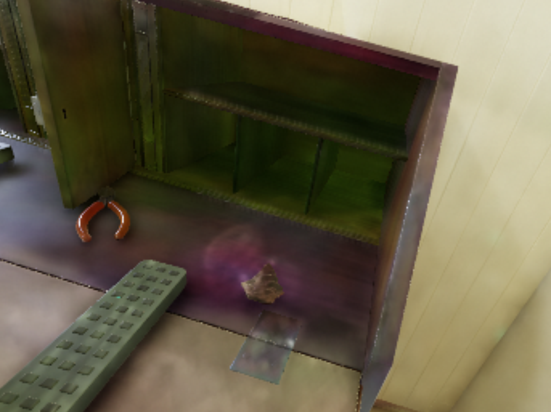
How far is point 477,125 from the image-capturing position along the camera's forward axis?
581 millimetres

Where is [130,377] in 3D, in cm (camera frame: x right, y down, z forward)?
(-10.0, 13.0, 25.2)

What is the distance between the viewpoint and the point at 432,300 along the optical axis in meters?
0.774

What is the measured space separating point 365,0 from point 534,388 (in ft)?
2.947

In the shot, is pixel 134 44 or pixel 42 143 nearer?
pixel 134 44

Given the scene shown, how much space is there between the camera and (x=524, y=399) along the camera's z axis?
1.915 ft

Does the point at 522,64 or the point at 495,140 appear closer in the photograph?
the point at 522,64

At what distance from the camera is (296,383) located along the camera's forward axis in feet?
0.811

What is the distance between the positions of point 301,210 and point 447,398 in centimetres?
91.9

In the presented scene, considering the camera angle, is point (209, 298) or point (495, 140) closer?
point (209, 298)

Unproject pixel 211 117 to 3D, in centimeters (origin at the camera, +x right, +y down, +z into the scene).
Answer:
(-10.1, -16.0, 63.4)

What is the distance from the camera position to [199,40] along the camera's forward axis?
0.543 m

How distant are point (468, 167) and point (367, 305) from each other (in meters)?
0.478

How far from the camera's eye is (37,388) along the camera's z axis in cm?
22.5

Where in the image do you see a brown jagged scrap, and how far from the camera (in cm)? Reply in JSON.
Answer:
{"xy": [261, 289], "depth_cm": 33.4}

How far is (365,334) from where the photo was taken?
29.4cm

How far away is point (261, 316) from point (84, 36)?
36.7cm

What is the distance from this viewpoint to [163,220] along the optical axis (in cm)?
44.3
